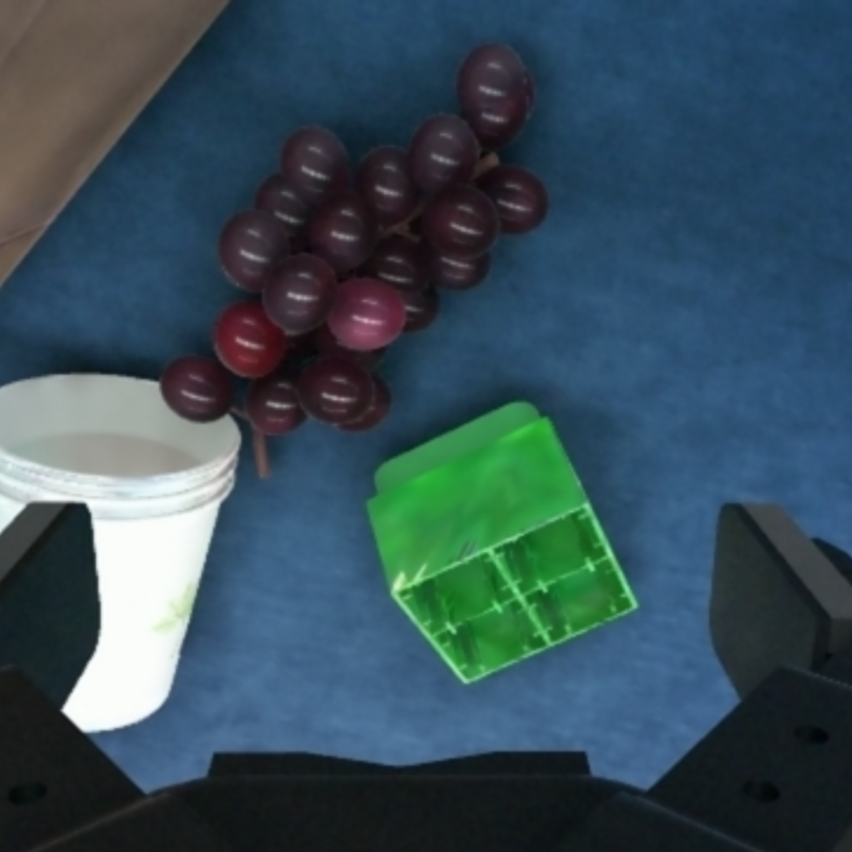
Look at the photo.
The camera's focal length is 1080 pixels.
### Along the approach direction, how far must the gripper still advance to reach the dark red grapes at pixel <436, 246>?
17.2 centimeters

### Break down the path from the hand to point <150, 778> into its three gripper-frame parts.
left 9.7 centimeters; down 17.5 centimeters; forward 19.6 centimeters

### What's the vertical misalignment between the gripper heading and the dark red grapes, seen in the wrist cam?
up 2.0 centimeters

### how much further forward from the fingertips to the green plastic container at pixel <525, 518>
14.5 centimeters

### The paper cup at pixel <43, 431>, left or right of the fingertips, and how much?
left 11.8 centimeters

### In gripper-forward terms, how far away is the paper cup at pixel <43, 431> from the tips?
18.8 centimeters

